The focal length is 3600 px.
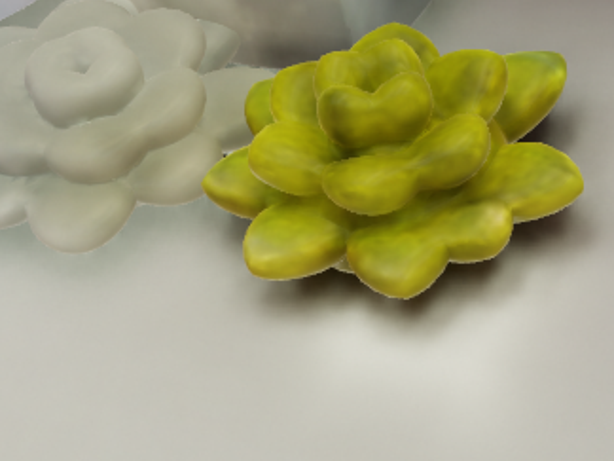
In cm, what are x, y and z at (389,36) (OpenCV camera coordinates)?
(0.8, -1.9, 35.4)

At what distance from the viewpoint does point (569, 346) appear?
339 mm

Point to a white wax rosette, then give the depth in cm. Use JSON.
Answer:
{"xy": [46, 150], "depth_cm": 35.9}

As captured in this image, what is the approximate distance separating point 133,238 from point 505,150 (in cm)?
4.0

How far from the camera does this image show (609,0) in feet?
1.23

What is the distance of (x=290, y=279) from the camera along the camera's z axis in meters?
0.35

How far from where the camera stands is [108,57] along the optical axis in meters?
0.36

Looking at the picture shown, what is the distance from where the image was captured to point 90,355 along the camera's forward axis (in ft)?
1.15

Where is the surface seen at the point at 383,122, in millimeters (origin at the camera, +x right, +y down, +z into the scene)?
(7, -10, 343)

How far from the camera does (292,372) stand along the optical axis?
34.3 cm

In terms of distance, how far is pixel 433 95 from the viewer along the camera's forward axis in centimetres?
35.0

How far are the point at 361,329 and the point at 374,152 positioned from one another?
0.67 inches

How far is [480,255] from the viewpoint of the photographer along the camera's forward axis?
1.119ft
